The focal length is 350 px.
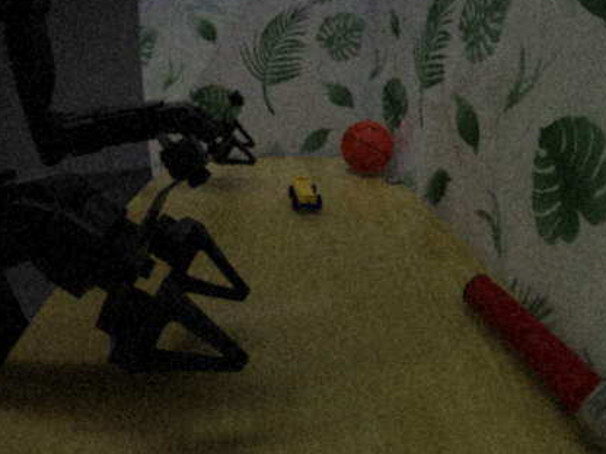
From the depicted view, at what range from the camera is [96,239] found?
0.20 m

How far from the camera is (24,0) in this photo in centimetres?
42.6

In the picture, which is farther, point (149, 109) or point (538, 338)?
point (149, 109)

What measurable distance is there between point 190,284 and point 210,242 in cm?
4.6

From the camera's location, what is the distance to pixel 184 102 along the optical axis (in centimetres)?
68.0

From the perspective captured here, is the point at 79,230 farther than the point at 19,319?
No

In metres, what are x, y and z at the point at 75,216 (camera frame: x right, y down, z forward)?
(-0.147, -0.009, 0.191)

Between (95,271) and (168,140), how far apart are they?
10.3 centimetres

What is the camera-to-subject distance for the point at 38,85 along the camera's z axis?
0.54m

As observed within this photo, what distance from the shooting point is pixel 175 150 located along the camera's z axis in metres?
0.21

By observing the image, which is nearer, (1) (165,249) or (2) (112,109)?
(1) (165,249)

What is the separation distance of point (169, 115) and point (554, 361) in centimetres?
73.3

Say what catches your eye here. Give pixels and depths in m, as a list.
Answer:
- orange basketball [363,154]: 0.780 m
- red cylinder [571,386]: 0.208 m

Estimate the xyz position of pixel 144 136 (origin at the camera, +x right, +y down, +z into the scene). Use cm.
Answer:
(-34.0, -19.9, 68.2)

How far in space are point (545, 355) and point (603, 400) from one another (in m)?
0.07

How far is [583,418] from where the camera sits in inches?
7.22

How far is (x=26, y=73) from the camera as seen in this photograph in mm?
512

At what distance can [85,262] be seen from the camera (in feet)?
0.65
